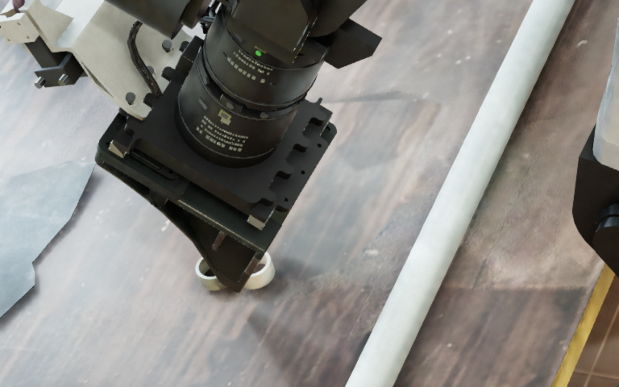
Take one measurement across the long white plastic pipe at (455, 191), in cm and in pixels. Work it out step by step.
True size ≈ 2.1 cm
Edges: (443, 185), (478, 202)
Size in pixels = √((478 − 443)² + (202 − 185)²) = 39 px
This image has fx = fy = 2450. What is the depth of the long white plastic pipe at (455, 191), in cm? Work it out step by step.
Depth = focal length × true size / size in pixels = 2450 × 2.1 / 39 = 131.9 cm
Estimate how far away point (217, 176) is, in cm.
122.6
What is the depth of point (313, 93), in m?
1.429
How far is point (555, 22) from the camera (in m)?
1.400
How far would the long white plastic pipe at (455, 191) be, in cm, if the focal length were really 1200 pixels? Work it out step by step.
Depth = focal length × true size / size in pixels = 1200 × 2.1 / 39 = 64.6 cm
